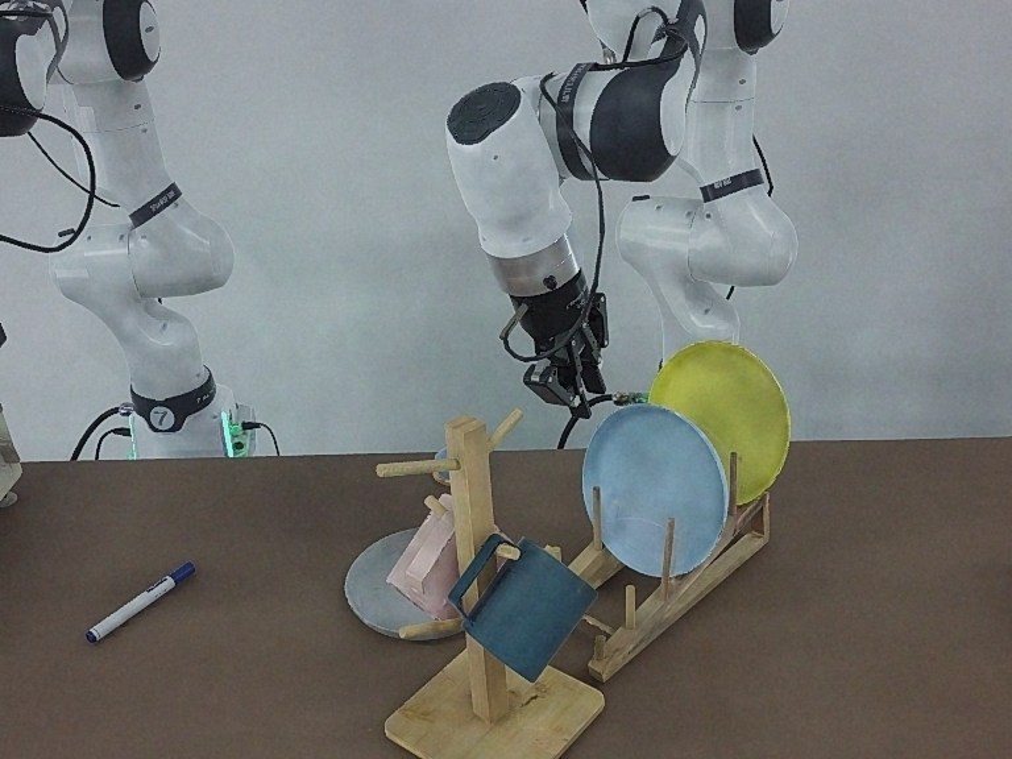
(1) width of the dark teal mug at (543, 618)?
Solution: That'd be about 10.4cm.
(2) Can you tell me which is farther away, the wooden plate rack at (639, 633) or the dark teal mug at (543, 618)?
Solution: The wooden plate rack is more distant.
